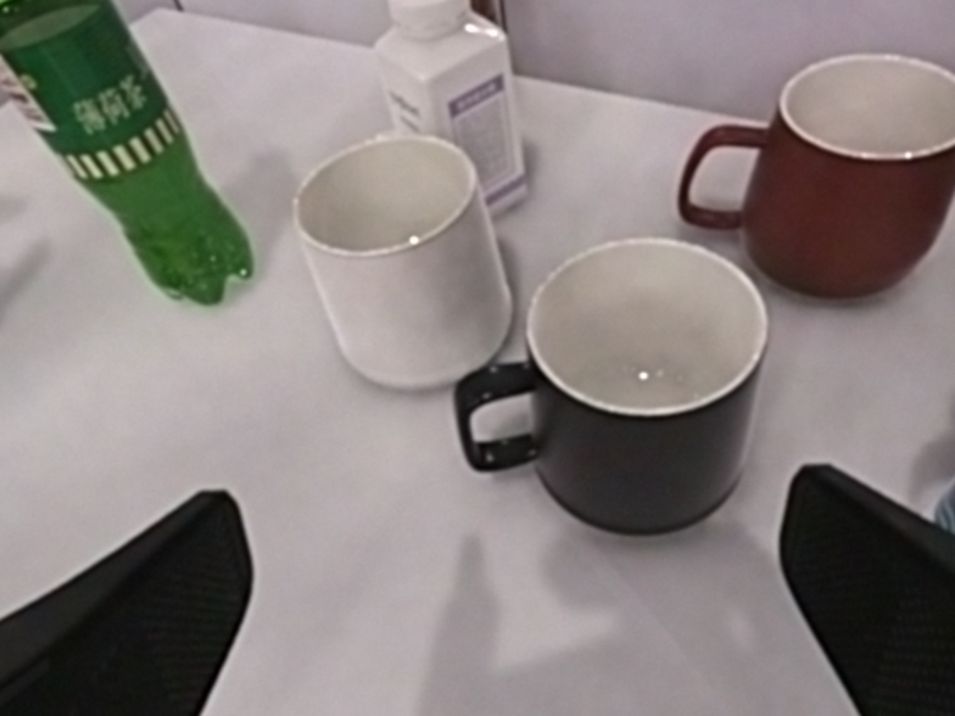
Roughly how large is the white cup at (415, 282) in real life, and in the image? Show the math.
Actual size ≈ 12.1 cm
Edge pixels: (365, 142), (451, 381)
Size in the image = √((451 − 365)² + (381 − 142)²) = 254 px
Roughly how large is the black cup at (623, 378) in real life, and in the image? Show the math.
Actual size ≈ 11.5 cm
Edge pixels: (561, 507), (689, 244)
Size in the image = √((689 − 561)² + (507 − 244)²) = 292 px
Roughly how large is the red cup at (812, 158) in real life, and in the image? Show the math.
Actual size ≈ 10.5 cm
Edge pixels: (724, 123), (948, 213)
Size in the image = √((948 − 724)² + (213 − 123)²) = 241 px
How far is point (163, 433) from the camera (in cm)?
34.6
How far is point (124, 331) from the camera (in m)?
0.394
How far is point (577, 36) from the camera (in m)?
0.456
